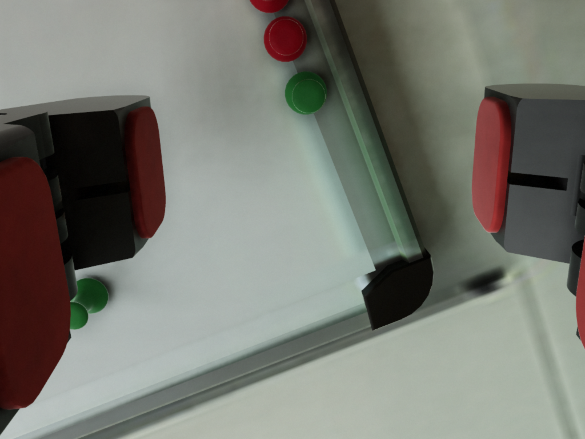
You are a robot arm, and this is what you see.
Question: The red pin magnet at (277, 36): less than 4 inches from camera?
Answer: no

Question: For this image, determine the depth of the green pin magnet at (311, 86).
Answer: about 7.0 inches

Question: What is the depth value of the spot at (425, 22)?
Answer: about 8.3 inches

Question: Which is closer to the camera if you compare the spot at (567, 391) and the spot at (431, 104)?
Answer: the spot at (431, 104)

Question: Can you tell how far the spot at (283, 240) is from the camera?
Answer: about 8.4 inches

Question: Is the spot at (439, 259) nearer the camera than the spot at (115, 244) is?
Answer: no

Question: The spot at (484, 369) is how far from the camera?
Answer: about 10.1 inches

